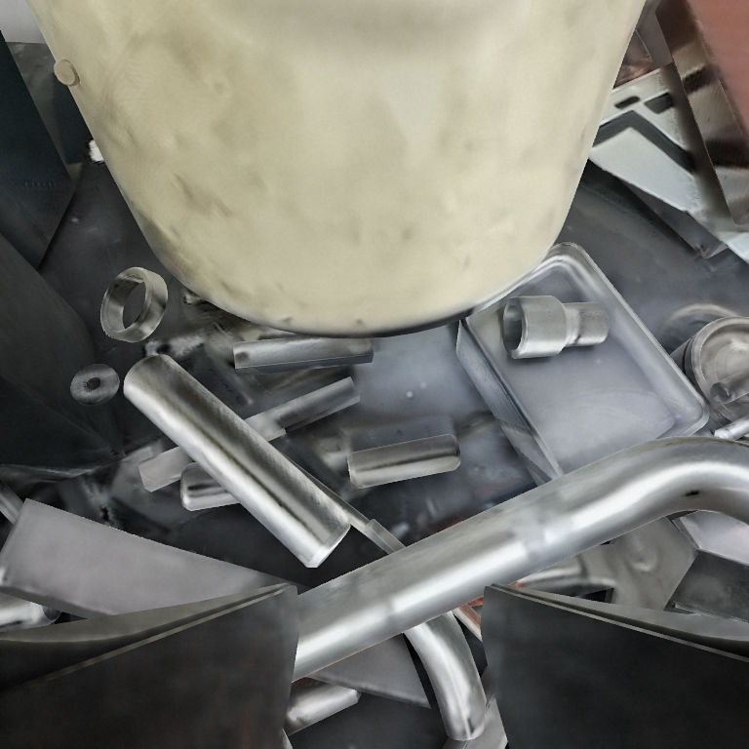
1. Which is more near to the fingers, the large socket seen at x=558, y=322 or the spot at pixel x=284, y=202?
closer: the spot at pixel x=284, y=202
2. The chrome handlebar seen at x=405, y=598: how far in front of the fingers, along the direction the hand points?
Estimated 38 mm.
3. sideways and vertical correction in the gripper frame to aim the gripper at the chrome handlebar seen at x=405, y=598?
To center the chrome handlebar seen at x=405, y=598 on the tool axis, the gripper moves 6 mm to the right and 39 mm down.
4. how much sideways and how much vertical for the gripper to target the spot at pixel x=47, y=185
180 mm to the left and 68 mm up to line up with the spot at pixel x=47, y=185.
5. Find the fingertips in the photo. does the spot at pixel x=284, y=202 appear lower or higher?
The spot at pixel x=284, y=202 is higher in the photo.
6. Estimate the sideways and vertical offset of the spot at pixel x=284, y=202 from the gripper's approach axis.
In the tool frame, pointing the fingers straight at the spot at pixel x=284, y=202 calls for a shift of 30 mm to the left and 67 mm up.
